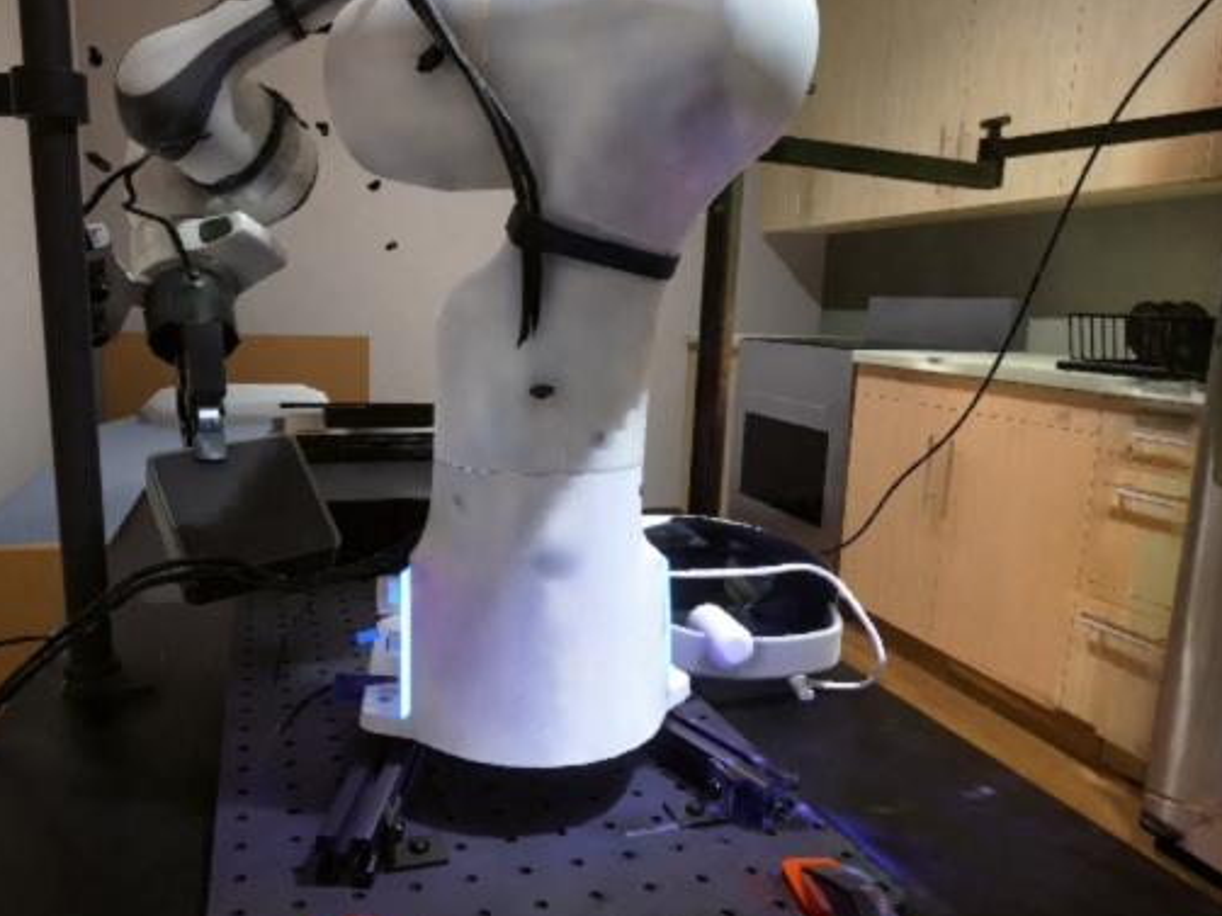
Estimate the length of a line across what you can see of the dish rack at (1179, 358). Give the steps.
Real span ≈ 13.1 cm
Opposite edges: (1135, 376), (1137, 313)
Span in the image = √((1137 − 1135)² + (376 − 313)²) = 63 px
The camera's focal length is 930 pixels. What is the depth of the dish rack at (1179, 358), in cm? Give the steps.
Depth = focal length × real span / span in the image = 930 × 13.1 / 63 = 193.4 cm
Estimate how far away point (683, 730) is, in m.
0.518
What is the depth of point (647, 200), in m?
0.405
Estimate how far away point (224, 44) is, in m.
0.698
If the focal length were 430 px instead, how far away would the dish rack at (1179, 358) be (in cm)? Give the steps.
Depth = focal length × real span / span in the image = 430 × 13.1 / 63 = 89.4 cm
